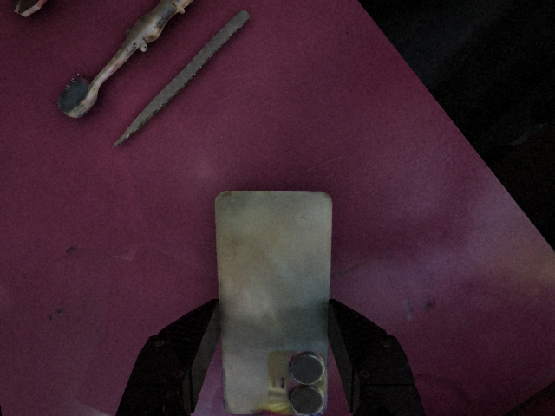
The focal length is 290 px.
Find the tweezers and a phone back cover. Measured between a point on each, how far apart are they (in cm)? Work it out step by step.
Tweezers: pixel (146, 115), depth ≈ 21.0 cm
Phone back cover: pixel (268, 347), depth ≈ 20.3 cm
Gap across the image ≈ 18.8 cm
Depth gap = 21.0 − 20.3 = 0.7 cm
Total distance = √(gap across the image² + depth gap²) = √(18.8² + 0.7²) = 18.8 cm
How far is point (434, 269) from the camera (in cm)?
23.6
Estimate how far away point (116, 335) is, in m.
0.248
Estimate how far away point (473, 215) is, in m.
0.228
